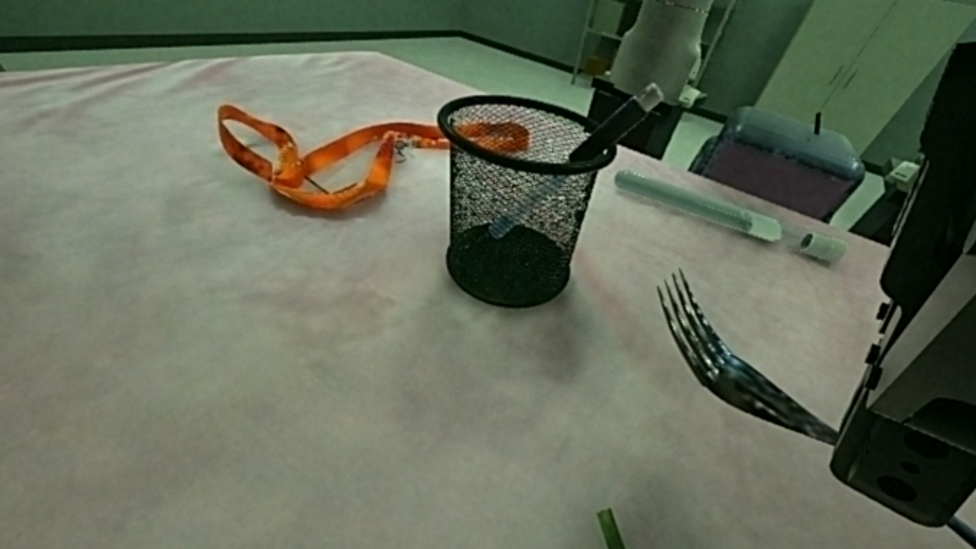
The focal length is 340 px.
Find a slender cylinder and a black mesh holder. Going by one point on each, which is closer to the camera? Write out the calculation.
Slender cylinder: pixel (750, 221), depth ~ 31.8 cm
Black mesh holder: pixel (500, 294), depth ~ 20.1 cm
Comparison: 20.1 < 31.8
Answer: black mesh holder
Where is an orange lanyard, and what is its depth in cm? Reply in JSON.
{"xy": [339, 166], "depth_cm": 29.2}
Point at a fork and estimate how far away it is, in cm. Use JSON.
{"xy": [748, 384], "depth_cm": 11.8}
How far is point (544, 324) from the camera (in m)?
0.202
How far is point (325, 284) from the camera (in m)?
0.196
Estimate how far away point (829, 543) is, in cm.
14.1
